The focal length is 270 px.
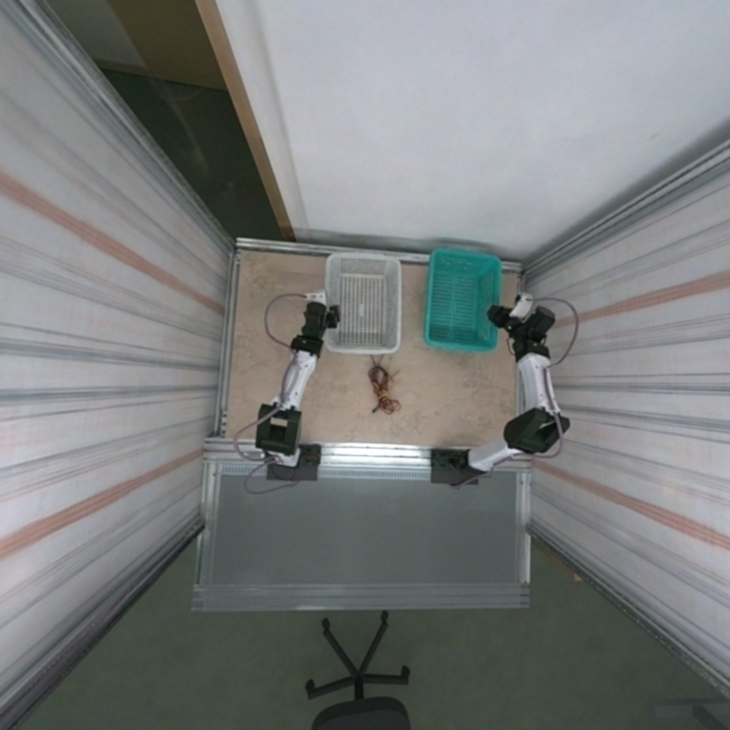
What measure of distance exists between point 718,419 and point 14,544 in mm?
1280

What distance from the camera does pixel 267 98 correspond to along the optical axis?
0.562m

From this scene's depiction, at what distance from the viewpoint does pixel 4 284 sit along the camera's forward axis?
1.252 ft

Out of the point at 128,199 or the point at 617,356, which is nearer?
the point at 128,199

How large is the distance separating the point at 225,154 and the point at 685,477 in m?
2.643

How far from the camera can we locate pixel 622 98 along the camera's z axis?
516 millimetres

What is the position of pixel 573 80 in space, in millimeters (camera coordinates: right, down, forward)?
(383, -523, 492)

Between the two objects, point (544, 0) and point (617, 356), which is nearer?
point (544, 0)

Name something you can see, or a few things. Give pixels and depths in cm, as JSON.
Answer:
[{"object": "white plastic basket", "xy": [333, 345], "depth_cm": 95.0}, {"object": "teal plastic basket", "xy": [491, 343], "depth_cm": 95.9}]

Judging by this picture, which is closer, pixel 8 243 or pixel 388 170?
pixel 8 243

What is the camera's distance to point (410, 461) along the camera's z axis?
102.3 centimetres

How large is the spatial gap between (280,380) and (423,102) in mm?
866

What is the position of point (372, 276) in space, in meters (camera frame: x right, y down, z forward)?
(0.030, -0.344, 1.045)

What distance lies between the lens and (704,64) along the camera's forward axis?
456 millimetres

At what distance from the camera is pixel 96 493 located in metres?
0.549

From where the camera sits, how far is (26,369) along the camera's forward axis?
0.414 metres

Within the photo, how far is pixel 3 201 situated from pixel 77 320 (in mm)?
187

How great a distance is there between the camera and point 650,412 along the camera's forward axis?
2.185 feet
